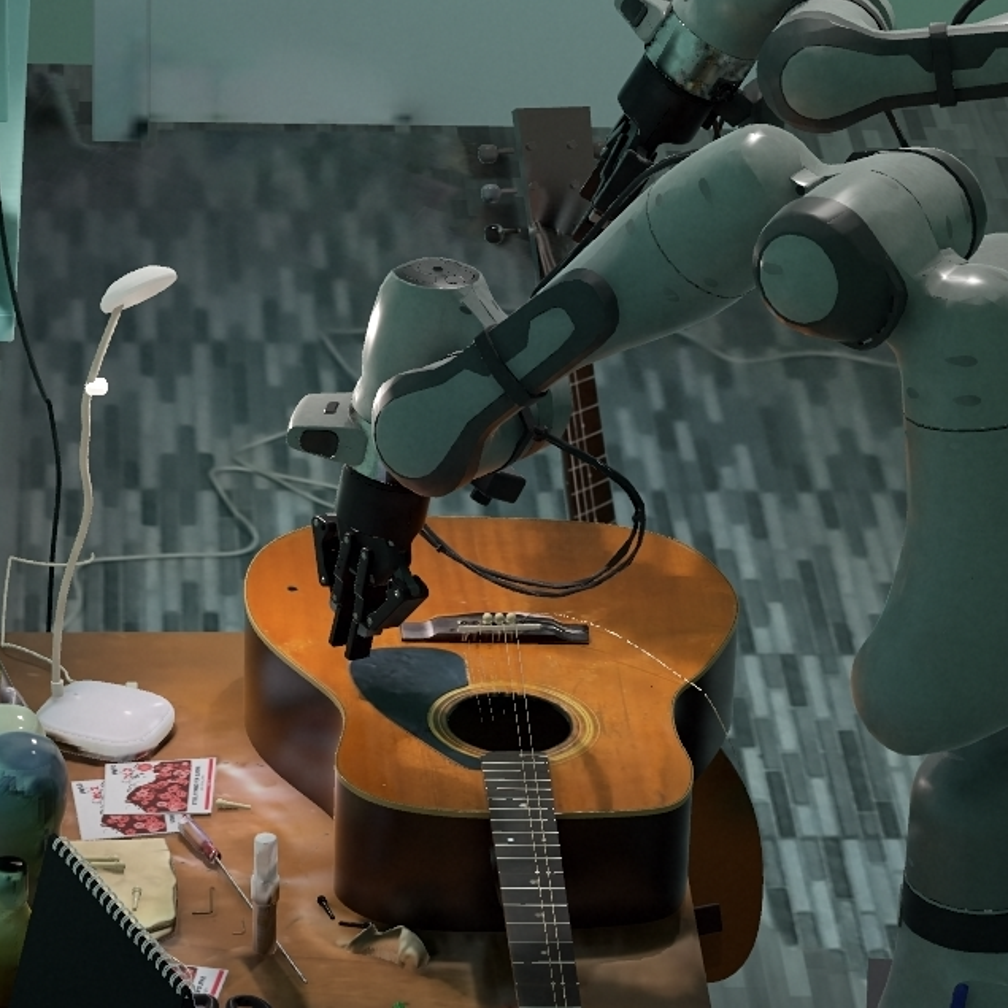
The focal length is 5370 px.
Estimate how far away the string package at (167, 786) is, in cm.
444.2
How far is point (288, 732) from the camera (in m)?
4.479
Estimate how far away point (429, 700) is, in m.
4.404
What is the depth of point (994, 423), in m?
3.927
